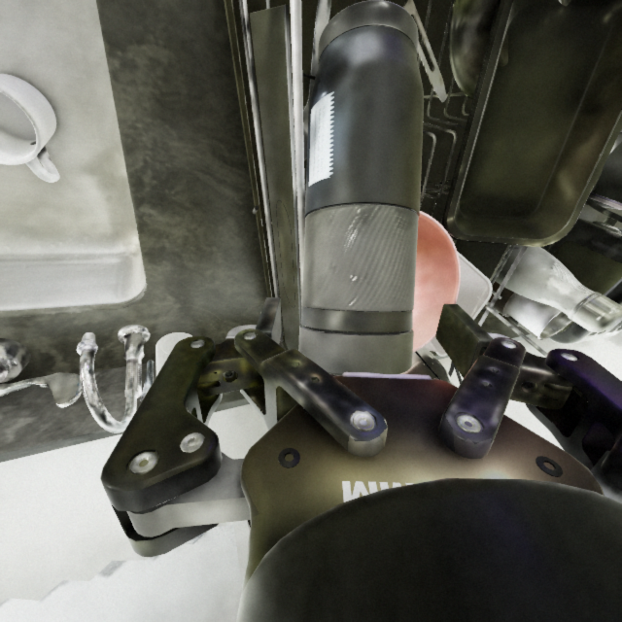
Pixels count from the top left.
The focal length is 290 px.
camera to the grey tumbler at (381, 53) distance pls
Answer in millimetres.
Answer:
153 millimeters or so.
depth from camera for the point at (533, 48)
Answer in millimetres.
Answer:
The camera is 235 millimeters from the point at (533, 48).
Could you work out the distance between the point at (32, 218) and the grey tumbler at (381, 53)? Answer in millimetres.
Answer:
They're about 487 millimeters apart.
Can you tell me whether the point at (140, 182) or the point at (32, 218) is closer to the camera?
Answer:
The point at (140, 182), it seems.
